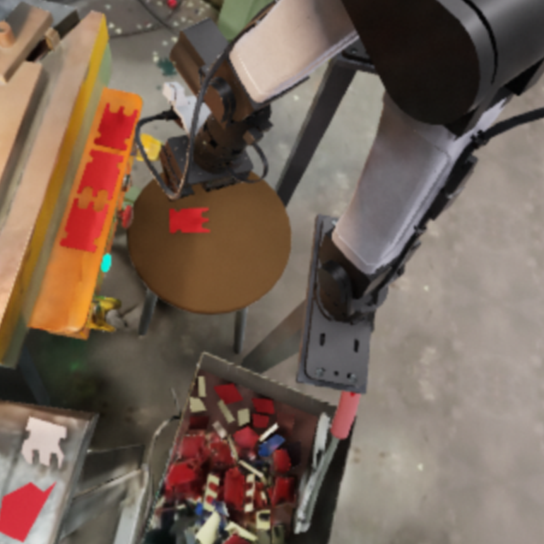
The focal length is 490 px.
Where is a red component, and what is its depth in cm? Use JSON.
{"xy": [91, 221], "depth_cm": 69.7}
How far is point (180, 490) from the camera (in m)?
0.840
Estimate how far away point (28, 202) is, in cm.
59.7
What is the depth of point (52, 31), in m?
0.658
